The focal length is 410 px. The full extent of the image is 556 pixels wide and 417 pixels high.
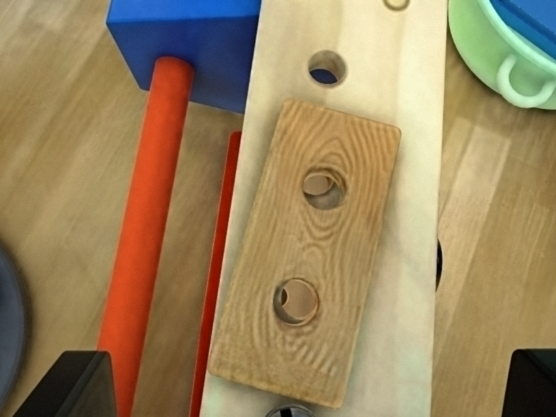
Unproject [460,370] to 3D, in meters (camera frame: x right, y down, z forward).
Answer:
(0.109, 0.097, 0.246)

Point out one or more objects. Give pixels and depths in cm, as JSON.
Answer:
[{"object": "light green basin", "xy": [526, 70], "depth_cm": 24.3}]

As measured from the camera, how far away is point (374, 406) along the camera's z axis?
124 mm

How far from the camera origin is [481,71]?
0.273m

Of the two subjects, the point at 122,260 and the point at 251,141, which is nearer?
the point at 251,141

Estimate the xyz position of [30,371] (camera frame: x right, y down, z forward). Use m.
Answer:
(-0.141, 0.093, 0.228)

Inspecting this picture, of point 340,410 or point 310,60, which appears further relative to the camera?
point 310,60

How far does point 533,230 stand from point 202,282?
0.702ft

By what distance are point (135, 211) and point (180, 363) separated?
0.340ft

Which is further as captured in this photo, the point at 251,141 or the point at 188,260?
the point at 188,260

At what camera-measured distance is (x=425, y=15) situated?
0.154 m

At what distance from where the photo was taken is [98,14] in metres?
0.277

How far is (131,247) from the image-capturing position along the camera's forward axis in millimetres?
177

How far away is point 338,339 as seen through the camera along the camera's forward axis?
4.67 inches

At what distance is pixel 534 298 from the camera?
25.8 centimetres

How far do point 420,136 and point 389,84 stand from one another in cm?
2.2

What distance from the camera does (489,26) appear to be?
24.0 cm

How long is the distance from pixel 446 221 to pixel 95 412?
24.7 centimetres
